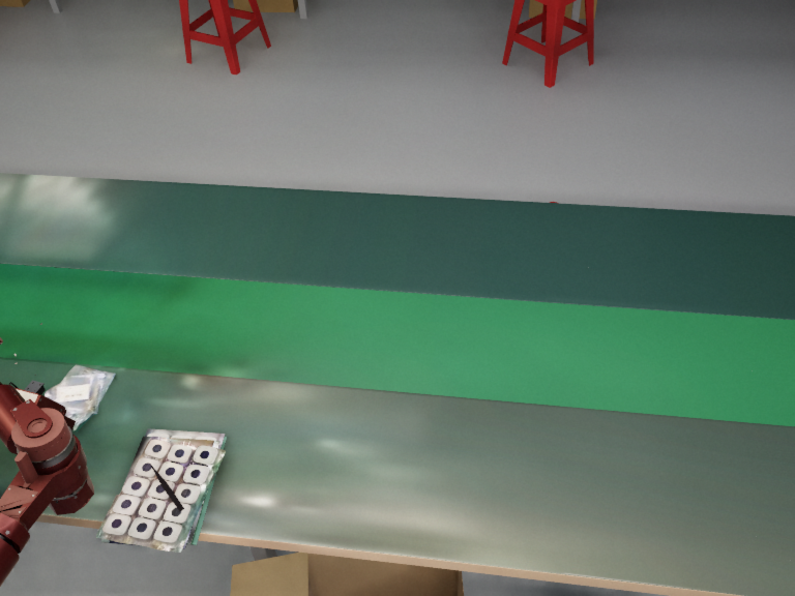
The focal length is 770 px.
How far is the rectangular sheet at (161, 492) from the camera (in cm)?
145.4
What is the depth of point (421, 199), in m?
2.025
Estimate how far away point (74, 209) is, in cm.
206.7
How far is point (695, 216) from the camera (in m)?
1.925
